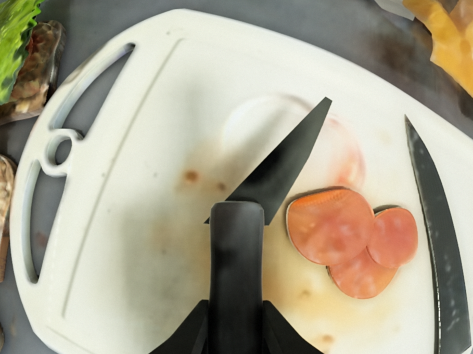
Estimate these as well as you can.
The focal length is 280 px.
[INFO] the crumpled plastic food bag seen at (457, 21) lateral displacement relative to the gripper: 15.7 centimeters to the right
[INFO] the black kitchen knife seen at (458, 313) lateral displacement relative to the gripper: 16.9 centimeters to the right
[INFO] TCP to the black kitchen knife seen at (458, 313) along tool axis: 3.1 centimeters
[INFO] jaw tips to the crumpled plastic food bag seen at (457, 21) forward along the tool axis: 8.1 centimeters
